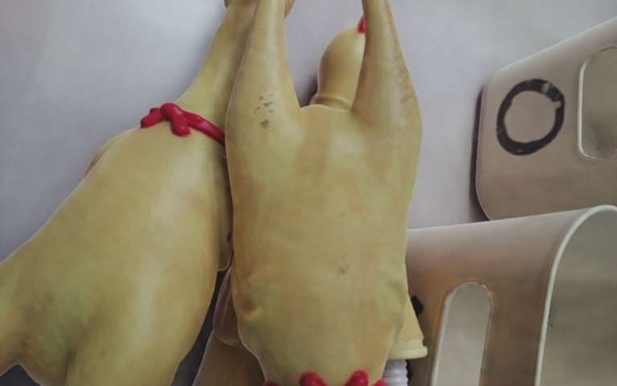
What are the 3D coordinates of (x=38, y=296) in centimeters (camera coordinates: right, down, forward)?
(-9.7, 3.7, 14.6)

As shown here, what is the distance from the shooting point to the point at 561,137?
29.2 cm

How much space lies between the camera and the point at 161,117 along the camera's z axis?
0.613 ft

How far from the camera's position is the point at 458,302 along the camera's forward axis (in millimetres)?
336

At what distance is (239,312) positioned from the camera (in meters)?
0.163

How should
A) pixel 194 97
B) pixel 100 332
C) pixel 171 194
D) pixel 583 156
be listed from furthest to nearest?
pixel 583 156
pixel 194 97
pixel 171 194
pixel 100 332

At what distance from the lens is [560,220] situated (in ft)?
0.599

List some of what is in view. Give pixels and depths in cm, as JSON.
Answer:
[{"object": "yellow rubber chicken", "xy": [308, 165], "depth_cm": 16.1}]

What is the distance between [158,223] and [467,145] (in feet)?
0.960

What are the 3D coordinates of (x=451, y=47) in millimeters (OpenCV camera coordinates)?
(129, -130, 366)

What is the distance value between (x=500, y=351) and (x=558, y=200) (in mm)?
172

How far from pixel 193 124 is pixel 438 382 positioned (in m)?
0.270

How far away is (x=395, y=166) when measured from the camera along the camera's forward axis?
16.6 cm

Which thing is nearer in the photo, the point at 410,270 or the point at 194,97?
the point at 194,97

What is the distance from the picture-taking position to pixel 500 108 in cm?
34.6

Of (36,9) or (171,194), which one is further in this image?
(36,9)

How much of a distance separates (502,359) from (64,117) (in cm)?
23.6

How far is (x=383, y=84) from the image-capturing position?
0.172 metres
